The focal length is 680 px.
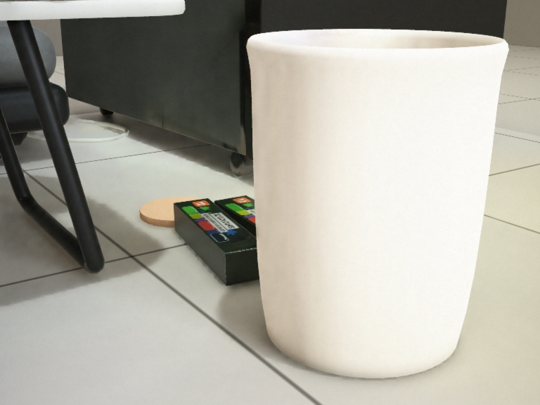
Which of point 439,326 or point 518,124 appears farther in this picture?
point 518,124

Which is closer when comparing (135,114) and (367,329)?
(367,329)

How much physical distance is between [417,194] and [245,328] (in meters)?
0.20

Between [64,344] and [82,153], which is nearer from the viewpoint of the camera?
[64,344]

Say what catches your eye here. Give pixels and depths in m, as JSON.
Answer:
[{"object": "printed box", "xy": [193, 218], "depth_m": 0.706}, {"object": "white bucket", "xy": [356, 173], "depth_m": 0.427}]

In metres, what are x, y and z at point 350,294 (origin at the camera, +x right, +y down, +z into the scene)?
(0.054, 0.061, 0.456)

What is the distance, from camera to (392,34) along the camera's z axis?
56.2cm

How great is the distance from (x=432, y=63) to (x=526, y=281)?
0.32m

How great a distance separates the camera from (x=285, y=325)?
1.630 feet

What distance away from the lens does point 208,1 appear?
0.94 metres

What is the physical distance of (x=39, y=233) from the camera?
75.7 centimetres

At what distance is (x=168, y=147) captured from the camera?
115.3 centimetres

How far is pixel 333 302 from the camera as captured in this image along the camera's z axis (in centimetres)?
46.2

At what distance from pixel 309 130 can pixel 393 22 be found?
593 mm

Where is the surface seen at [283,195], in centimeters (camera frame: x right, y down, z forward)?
(0.9, -0.5, 46.0)

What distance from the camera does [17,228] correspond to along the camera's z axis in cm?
77.2

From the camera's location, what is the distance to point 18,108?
1.00 meters

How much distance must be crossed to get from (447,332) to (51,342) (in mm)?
298
